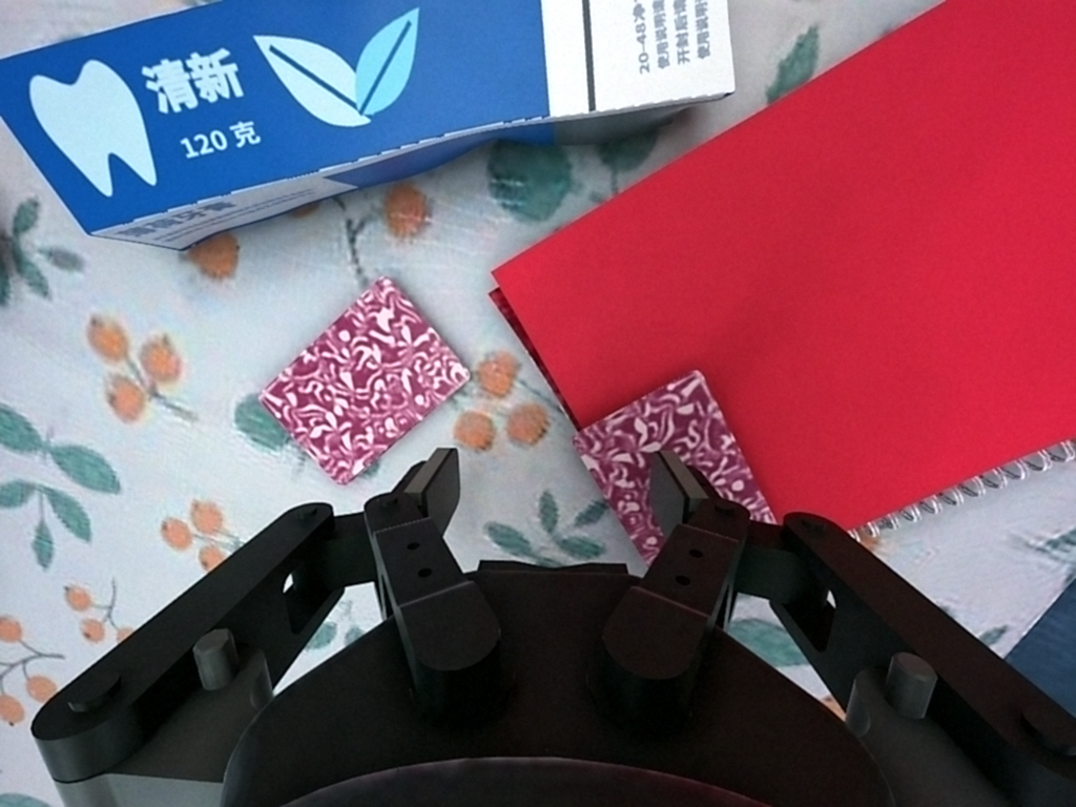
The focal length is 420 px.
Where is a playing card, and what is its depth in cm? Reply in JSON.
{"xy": [377, 390], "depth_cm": 18.9}
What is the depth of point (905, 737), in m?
0.059
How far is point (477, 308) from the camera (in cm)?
18.3
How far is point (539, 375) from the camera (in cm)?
18.7
